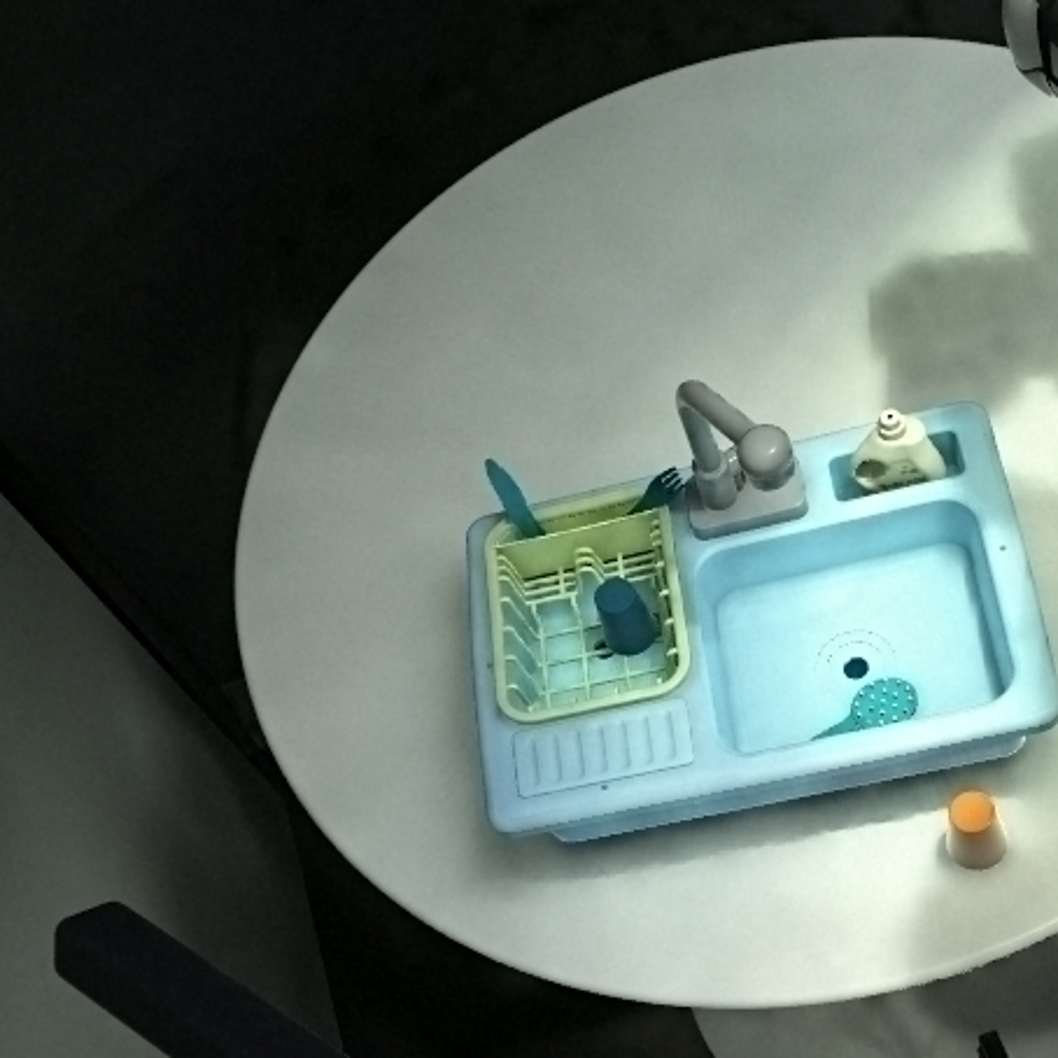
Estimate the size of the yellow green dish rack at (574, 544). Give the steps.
Actual size: about 14.3 cm
Edge pixels: (489, 619), (682, 591)
Apparent size = sqrt((682 - 489)^2 + (619 - 591)^2) = 195 px
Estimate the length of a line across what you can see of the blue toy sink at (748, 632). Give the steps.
Actual size: about 27.2 cm
Edge pixels: (698, 380), (780, 787)
Apparent size = sqrt((780 - 698)^2 + (787 - 380)^2) = 415 px
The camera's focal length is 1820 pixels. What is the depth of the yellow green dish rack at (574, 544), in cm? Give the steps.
Distance from the camera = focal length * actual size / apparent size = 1820 * 14.3 / 195 = 133.5 cm
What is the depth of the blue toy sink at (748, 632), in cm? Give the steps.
Distance from the camera = focal length * actual size / apparent size = 1820 * 27.2 / 415 = 119.3 cm
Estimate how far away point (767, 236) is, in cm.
155.1
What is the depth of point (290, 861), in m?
2.61
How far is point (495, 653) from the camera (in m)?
1.30
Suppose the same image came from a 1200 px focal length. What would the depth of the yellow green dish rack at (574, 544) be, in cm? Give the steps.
Distance from the camera = focal length * actual size / apparent size = 1200 * 14.3 / 195 = 88.0 cm
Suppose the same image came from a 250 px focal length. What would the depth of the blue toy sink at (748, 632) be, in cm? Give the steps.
Distance from the camera = focal length * actual size / apparent size = 250 * 27.2 / 415 = 16.4 cm
